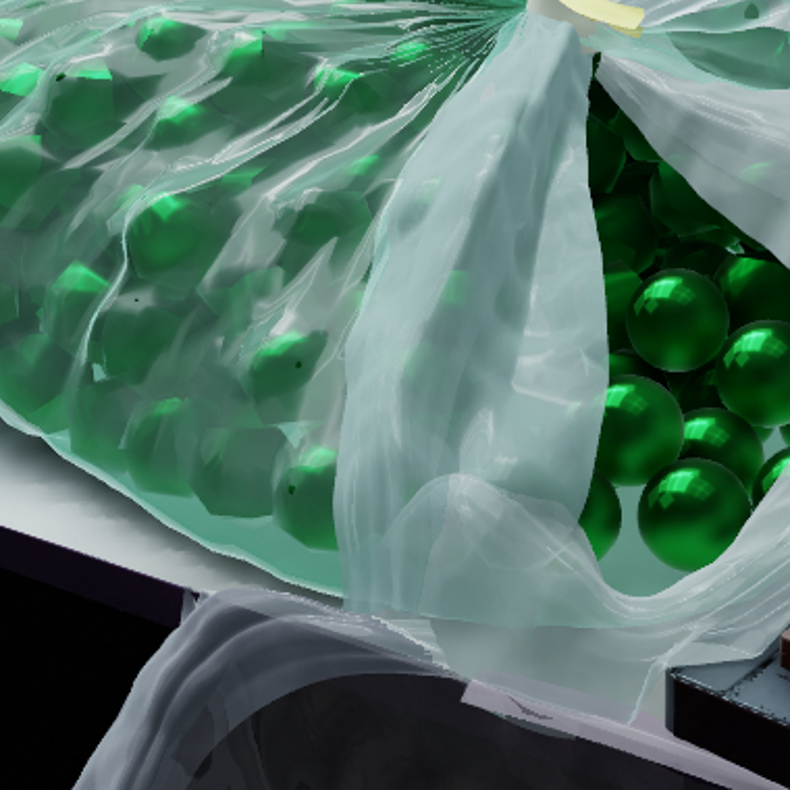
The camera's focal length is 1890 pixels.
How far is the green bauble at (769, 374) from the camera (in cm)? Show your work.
Physical size ≈ 3.8 cm
Endpoints: (769, 320), (769, 427)
Apparent size = 427 - 320 = 107 px
Distance from the camera = focal length × physical size / apparent size = 1890 × 3.8 / 107 = 67.1 cm
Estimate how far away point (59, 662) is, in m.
1.78
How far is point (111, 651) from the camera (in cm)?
180.2
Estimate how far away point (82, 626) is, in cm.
184.2
